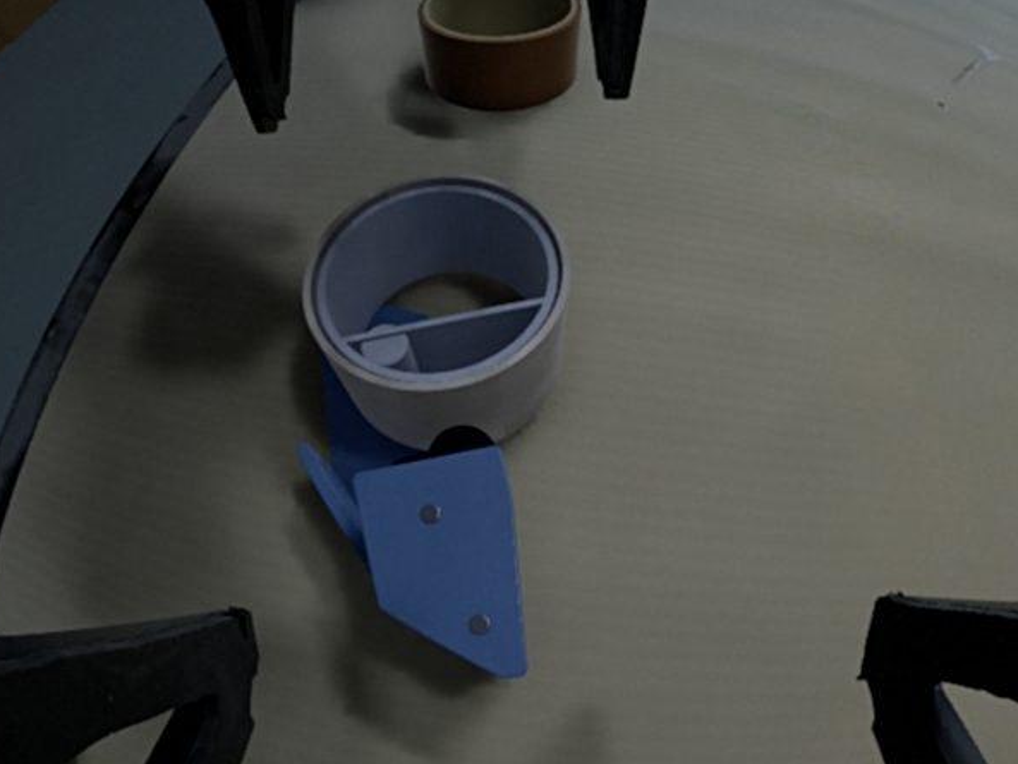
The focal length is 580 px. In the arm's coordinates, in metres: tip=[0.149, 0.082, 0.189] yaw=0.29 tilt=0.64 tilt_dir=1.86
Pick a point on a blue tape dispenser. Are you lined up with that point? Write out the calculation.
Blue tape dispenser: at (383, 507)
Spot straight below the gripper: (543, 657)
Error right in the image ≈ -0.040 m
Error up in the image ≈ 0.035 m
Image right, in the arm's axes = (cos(yaw), sin(yaw)) = (cos(0.29), sin(0.29)) = (0.958, 0.286)
Image up, in the arm's axes = (-sin(yaw), cos(yaw)) = (-0.286, 0.958)
Move = error right × image right + error up × image up = -0.040 × (0.958, 0.286) + 0.035 × (-0.286, 0.958) = (-0.048, 0.022) m
New position = tip + move = (0.149, 0.082) + (-0.048, 0.022) = (0.101, 0.104) m
Length of the move = √((-0.048)² + 0.022²) = 0.053 m
Lined up (within 0.02 m)? 0.053 ≥ 0.02, so no
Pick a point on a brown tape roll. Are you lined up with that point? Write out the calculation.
Brown tape roll: at (486, 66)
Spot straight below the gripper: (543, 657)
Error right in the image ≈ -0.026 m
Error up in the image ≈ 0.249 m
Image right, in the arm's axes = (cos(yaw), sin(yaw)) = (cos(0.29), sin(0.29)) = (0.958, 0.286)
Image up, in the arm's axes = (-sin(yaw), cos(yaw)) = (-0.286, 0.958)
Move = error right × image right + error up × image up = -0.026 × (0.958, 0.286) + 0.249 × (-0.286, 0.958) = (-0.096, 0.231) m
New position = tip + move = (0.149, 0.082) + (-0.096, 0.231) = (0.053, 0.313) m
Length of the move = √((-0.096)² + 0.231²) = 0.250 m
Lined up (within 0.02 m)? 0.250 ≥ 0.02, so no
